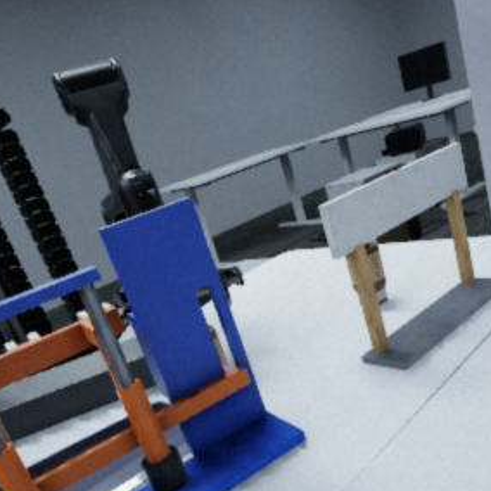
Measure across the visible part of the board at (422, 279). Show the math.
True size ~ 18.4 cm
Edge pixels: (378, 178), (447, 335)
Size in the image = sqrt((447 - 378)**2 + (335 - 178)**2) = 171 px
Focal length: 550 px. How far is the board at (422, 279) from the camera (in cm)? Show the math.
Depth = focal length * true size / size in the image = 550 * 18.4 / 171 = 59.2 cm
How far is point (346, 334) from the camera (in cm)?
68.9
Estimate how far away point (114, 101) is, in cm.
79.6
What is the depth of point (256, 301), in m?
0.925
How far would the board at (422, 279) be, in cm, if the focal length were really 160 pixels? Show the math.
Depth = focal length * true size / size in the image = 160 * 18.4 / 171 = 17.2 cm
